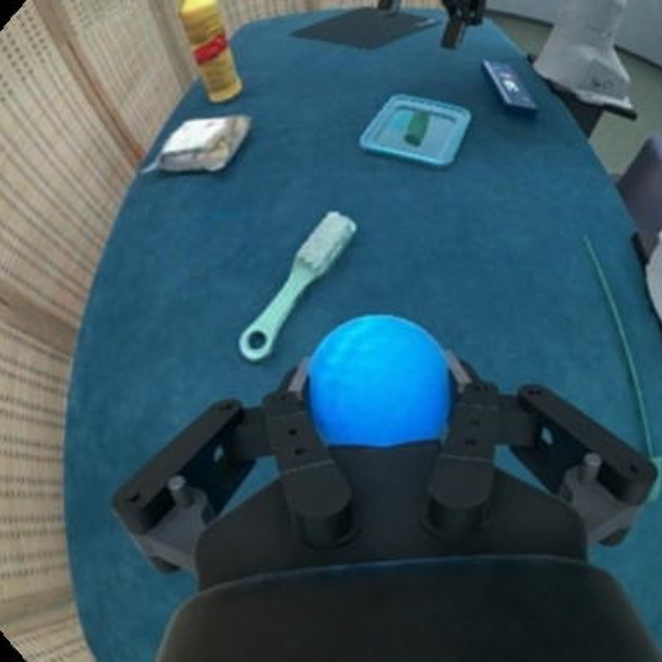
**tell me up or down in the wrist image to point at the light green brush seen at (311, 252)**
Up.

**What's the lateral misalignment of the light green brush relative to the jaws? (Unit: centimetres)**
Left by 5.5cm.

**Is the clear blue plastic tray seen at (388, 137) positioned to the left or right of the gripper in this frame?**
Right.

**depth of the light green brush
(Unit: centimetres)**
28.8cm.

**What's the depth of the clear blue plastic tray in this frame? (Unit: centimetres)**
37.5cm.

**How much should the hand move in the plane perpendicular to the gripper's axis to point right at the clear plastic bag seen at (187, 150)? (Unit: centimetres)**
Left by 23.7cm, up by 18.6cm.

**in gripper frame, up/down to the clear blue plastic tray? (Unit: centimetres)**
Up by 18.8cm.

